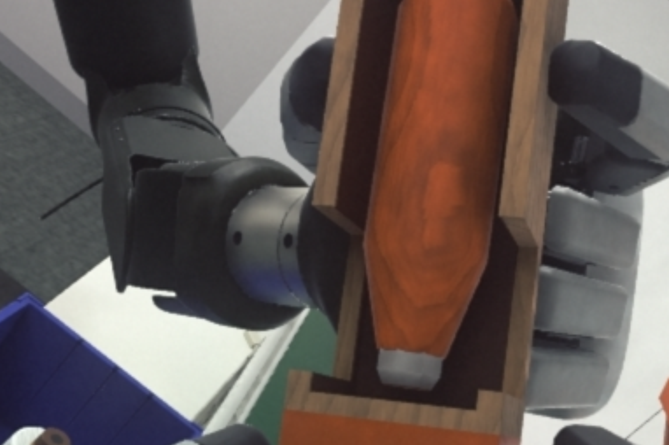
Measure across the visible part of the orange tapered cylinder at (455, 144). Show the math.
Actual span ≈ 2.6 cm
Endpoints: (380, 135), (502, 151)
Apparent span = √((502 - 380)² + (151 - 135)²) = 123 px
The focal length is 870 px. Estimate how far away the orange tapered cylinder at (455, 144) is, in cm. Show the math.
Distance from the camera = focal length × actual span / apparent span = 870 × 2.6 / 123 = 18.4 cm
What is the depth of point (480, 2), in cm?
18.0
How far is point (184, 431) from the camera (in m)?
0.855
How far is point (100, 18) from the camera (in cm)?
49.8
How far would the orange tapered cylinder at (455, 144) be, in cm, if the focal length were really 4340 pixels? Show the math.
Distance from the camera = focal length × actual span / apparent span = 4340 × 2.6 / 123 = 91.7 cm
